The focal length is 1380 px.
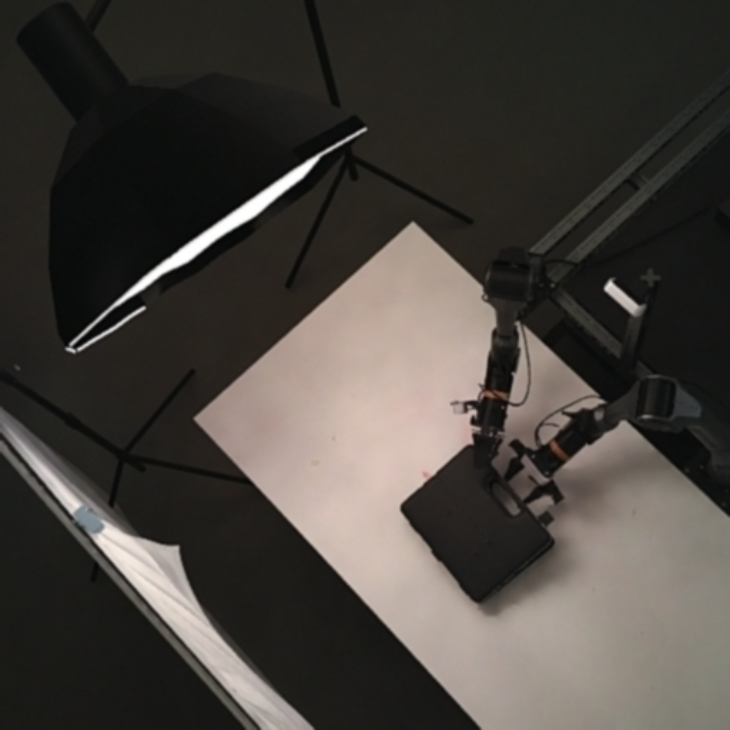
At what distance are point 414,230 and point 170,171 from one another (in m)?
1.304

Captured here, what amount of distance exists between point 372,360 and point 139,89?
1.132 meters

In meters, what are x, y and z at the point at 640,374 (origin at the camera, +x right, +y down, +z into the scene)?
(0.618, 0.021, 3.093)

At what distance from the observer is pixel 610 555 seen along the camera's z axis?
2.933 metres

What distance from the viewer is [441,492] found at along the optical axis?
2.936 meters

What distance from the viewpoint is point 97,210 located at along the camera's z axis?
2054mm

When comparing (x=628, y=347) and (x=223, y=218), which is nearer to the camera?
(x=223, y=218)

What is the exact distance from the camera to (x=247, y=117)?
80.93 inches

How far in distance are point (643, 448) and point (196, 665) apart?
1.306m

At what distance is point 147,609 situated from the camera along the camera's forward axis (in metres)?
2.091

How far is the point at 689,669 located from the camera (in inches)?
111.70

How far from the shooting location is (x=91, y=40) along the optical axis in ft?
7.285

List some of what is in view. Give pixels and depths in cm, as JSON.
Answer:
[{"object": "black carrying case", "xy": [438, 506], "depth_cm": 293.4}]

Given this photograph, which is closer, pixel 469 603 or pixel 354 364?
pixel 469 603

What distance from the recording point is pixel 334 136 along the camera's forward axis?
2.102 m

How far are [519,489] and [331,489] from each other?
41.3cm

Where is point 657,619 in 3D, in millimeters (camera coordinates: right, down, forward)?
(611, 530, 2878)

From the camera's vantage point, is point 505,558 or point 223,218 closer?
point 223,218
